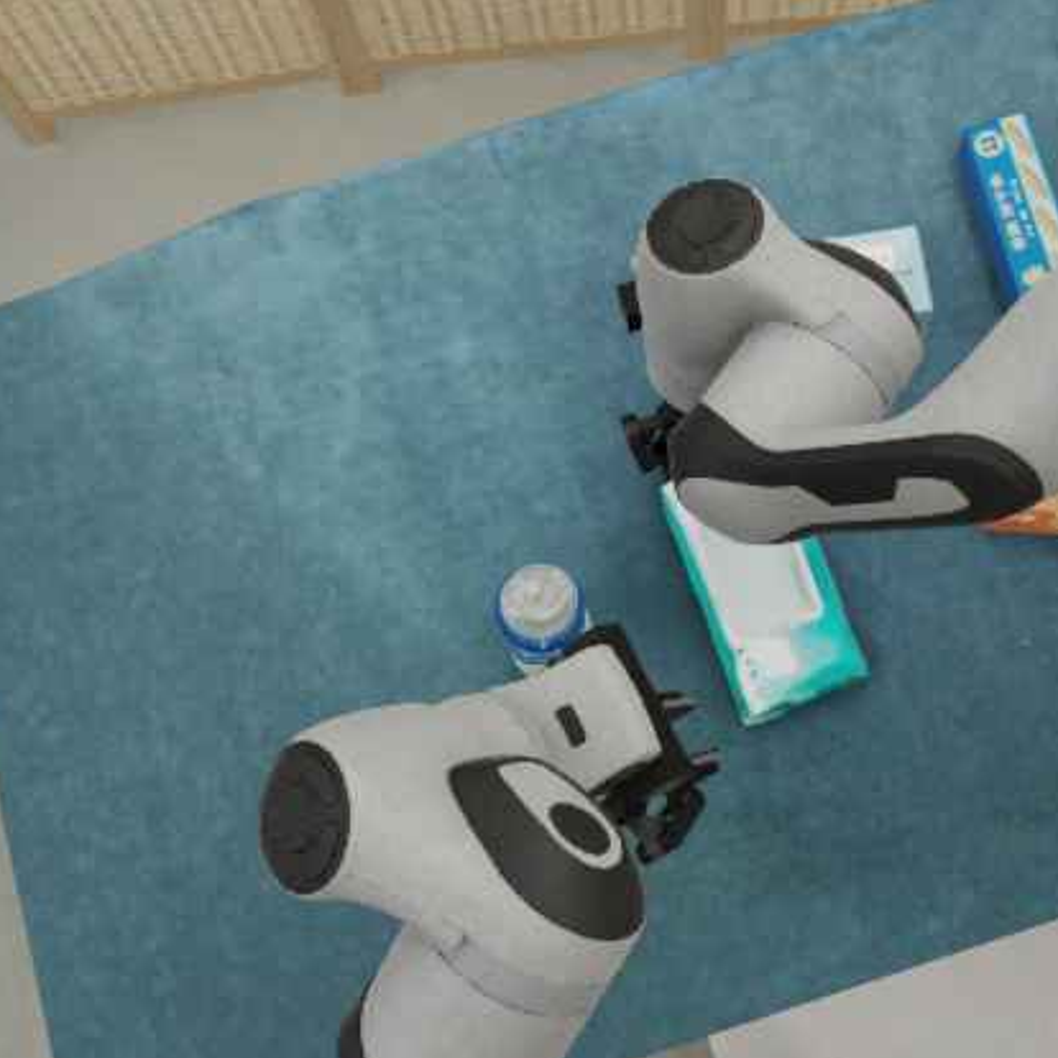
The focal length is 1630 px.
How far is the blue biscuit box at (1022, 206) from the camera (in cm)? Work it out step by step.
True span ≈ 6.0 cm
Edges: (979, 221), (1055, 195)
Span in the image = sqrt((1055 - 979)^2 + (221 - 195)^2) = 80 px
Depth = focal length * true span / span in the image = 1630 * 6.0 / 80 = 122.2 cm
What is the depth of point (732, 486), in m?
0.93
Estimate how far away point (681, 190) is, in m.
0.96
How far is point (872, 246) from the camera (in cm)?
122.2
